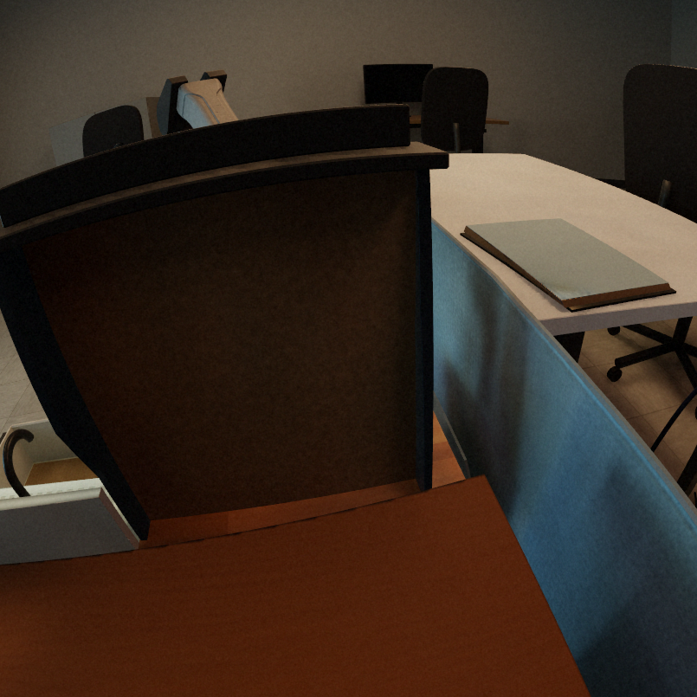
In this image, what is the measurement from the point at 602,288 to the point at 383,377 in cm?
32.0

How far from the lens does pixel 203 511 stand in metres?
0.484

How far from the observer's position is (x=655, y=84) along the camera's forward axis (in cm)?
96.2

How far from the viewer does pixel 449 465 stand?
0.523 metres

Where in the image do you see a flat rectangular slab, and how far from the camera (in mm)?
(563, 268), 566 mm

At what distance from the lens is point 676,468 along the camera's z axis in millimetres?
1074

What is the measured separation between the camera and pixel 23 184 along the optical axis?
273 mm

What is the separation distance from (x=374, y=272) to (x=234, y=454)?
234 mm

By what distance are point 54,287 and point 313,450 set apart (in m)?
0.299

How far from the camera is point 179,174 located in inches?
11.75

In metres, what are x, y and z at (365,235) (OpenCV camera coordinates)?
(0.013, -0.089, 0.350)

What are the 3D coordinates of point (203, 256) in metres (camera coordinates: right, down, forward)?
(-0.114, -0.073, 0.337)

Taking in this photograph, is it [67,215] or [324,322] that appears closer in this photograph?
[67,215]

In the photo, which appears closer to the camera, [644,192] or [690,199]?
[690,199]

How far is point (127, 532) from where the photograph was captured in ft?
1.422

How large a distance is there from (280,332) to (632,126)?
142.8 cm

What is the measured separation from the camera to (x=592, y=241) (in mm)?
665
